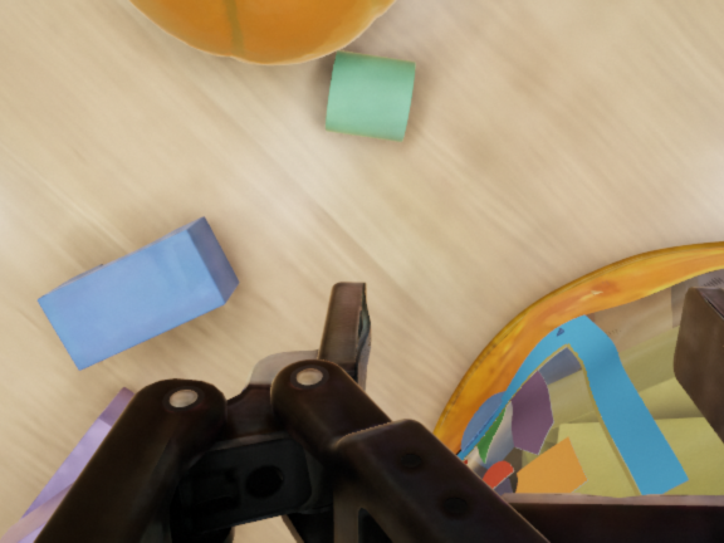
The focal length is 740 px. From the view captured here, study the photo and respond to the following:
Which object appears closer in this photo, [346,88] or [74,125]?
[346,88]

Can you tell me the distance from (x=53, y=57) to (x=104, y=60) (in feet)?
0.077

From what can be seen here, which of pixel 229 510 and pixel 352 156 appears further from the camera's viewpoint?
pixel 352 156

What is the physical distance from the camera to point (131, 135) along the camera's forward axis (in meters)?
0.347

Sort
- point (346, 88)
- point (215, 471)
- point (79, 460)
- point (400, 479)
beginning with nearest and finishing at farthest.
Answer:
point (400, 479), point (215, 471), point (346, 88), point (79, 460)

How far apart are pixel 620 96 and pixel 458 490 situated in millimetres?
300

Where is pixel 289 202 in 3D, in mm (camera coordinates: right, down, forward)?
(-35, -33, 354)

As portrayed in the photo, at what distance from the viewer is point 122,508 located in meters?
0.087

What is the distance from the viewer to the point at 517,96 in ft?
1.120

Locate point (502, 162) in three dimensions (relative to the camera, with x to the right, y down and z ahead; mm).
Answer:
(67, -52, 349)

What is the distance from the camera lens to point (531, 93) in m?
0.341

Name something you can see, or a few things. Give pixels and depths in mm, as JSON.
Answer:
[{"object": "small blue block", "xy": [182, 277], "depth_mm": 323}, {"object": "small green block", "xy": [386, 86], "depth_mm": 323}]

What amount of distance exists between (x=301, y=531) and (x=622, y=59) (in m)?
0.292

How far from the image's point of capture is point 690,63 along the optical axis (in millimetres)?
337

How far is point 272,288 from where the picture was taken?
0.364 meters

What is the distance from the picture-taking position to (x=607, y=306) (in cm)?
33.1

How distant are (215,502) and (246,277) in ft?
0.843

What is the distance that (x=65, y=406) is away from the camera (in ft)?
1.245
